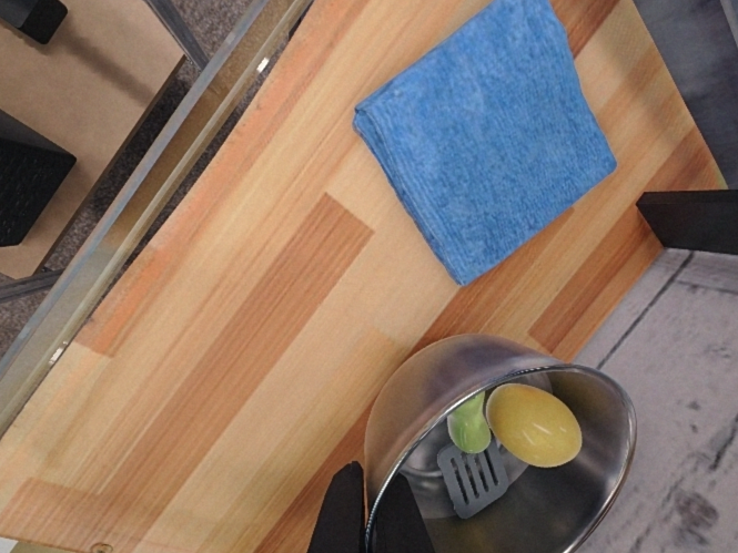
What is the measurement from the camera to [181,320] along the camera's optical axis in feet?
0.382

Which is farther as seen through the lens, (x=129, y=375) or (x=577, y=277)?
(x=577, y=277)

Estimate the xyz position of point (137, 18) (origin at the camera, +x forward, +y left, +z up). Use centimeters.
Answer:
(34.4, 31.8, 35.4)

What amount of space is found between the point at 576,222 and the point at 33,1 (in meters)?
0.610

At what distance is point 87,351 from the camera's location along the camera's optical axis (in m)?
0.111

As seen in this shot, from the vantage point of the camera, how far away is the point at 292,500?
0.506 feet

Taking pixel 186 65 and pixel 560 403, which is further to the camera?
pixel 186 65

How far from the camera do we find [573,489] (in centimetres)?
12.9

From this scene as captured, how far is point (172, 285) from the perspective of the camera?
0.112 metres

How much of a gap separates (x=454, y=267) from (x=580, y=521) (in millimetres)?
131

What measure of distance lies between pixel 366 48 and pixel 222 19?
0.632 metres

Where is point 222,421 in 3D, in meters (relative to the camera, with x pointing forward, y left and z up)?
(0.132, 0.075, -0.074)

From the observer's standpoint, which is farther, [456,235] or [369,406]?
[369,406]

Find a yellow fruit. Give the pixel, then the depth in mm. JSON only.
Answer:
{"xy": [535, 432], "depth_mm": 112}

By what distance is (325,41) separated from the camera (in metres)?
0.103

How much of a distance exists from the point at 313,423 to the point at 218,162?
5.47 inches

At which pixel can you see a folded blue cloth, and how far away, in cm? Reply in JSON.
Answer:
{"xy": [507, 91], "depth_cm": 11.9}

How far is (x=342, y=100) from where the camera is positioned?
0.110 meters

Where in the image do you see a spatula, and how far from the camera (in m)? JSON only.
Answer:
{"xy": [473, 422], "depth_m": 0.110}

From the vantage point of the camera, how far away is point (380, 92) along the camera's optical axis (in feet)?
0.349
